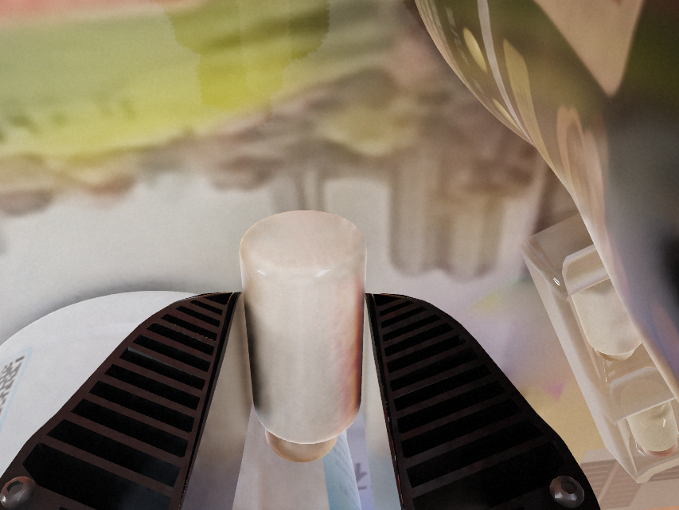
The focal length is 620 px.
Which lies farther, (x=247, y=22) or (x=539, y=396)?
(x=539, y=396)

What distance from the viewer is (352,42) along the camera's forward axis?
6.62 inches

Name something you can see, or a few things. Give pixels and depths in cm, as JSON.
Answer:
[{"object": "white vial", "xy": [303, 312], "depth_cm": 9.4}]

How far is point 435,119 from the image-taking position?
18.6 cm

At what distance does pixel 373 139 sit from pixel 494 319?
0.318 feet

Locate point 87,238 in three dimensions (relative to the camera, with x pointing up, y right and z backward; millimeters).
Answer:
(5, -80, -195)

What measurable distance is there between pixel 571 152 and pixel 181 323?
6.2 cm

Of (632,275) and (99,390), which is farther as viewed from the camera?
(99,390)

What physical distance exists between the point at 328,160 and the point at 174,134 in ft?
0.152

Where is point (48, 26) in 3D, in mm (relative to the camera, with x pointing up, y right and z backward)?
(58, -74, -155)

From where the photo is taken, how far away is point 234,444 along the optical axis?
0.099m

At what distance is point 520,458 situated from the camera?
0.258ft

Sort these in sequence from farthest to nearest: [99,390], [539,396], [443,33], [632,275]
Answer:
[539,396] → [443,33] → [99,390] → [632,275]

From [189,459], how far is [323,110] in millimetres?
124

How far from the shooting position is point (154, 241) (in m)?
0.199

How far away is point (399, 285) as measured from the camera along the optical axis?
22.6 centimetres

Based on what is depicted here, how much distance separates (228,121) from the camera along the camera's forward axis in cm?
17.7

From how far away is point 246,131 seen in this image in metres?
0.180
